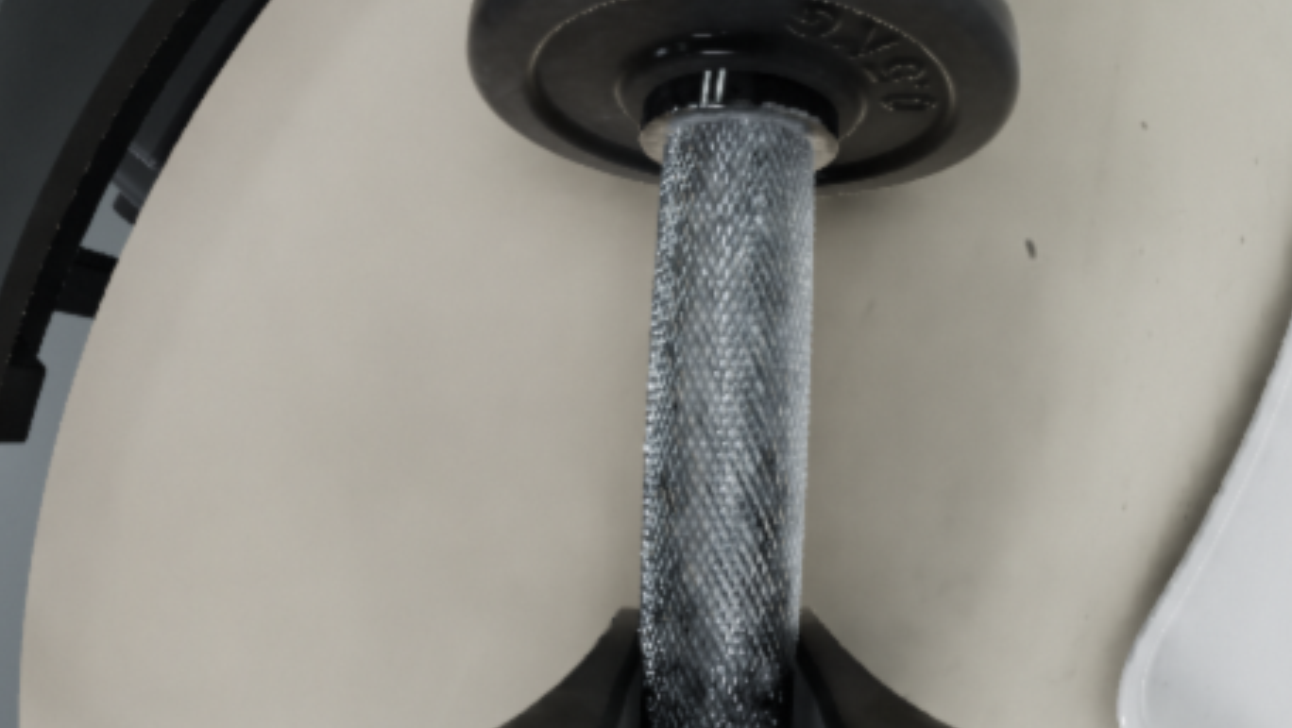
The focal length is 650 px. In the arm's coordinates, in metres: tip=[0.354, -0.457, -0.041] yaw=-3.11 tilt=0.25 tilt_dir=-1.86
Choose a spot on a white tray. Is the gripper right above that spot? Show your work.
White tray: pixel (1276, 686)
Spot straight below the gripper: (703, 604)
Gap right in the image: about 0.206 m
Gap up in the image: about -0.066 m
Image right, in the arm's axes = (cos(yaw), sin(yaw)) = (cos(-3.11), sin(-3.11)) = (-1.000, -0.032)
Image up, in the arm's axes = (-sin(yaw), cos(yaw)) = (0.032, -1.000)
Move = gap right * image right + gap up * image up = 0.206 * (-1.000, -0.032) + (-0.066) * (0.032, -1.000) = (-0.208, 0.059) m
New position = tip + move = (0.354, -0.457) + (-0.208, 0.059) = (0.146, -0.398) m
Length of the move = sqrt((-0.208)^2 + 0.059^2) = 0.216 m
Lined up (within 0.02 m)? 0.216 >= 0.02, so no
